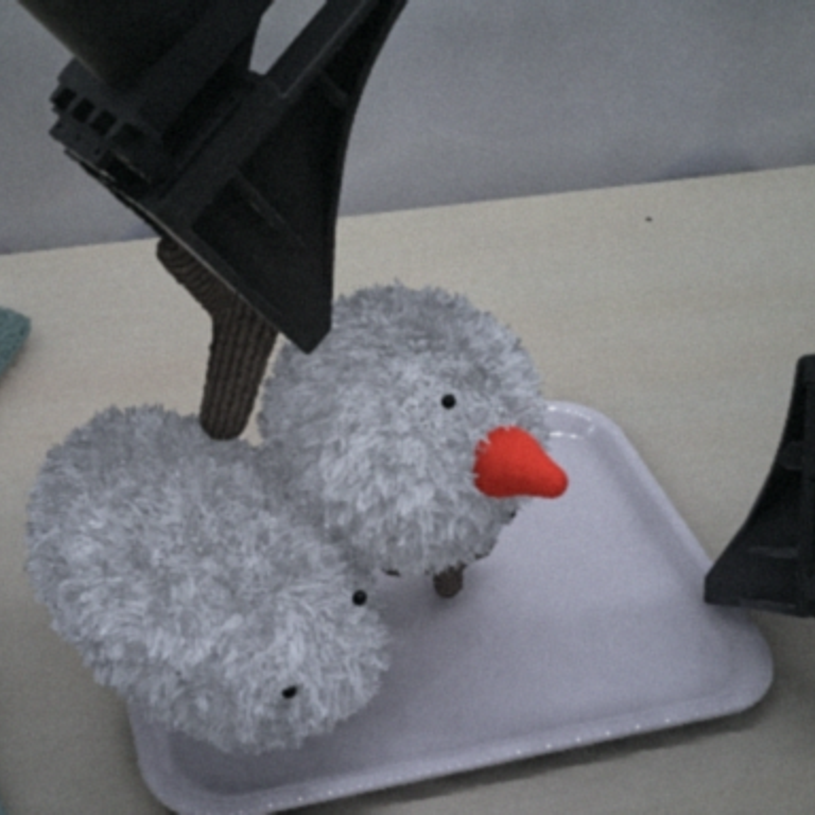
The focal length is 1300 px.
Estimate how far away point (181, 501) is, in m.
0.422
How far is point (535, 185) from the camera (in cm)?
88.2
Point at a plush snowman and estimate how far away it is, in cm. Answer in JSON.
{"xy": [370, 421], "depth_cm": 43.7}
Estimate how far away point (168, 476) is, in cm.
42.8
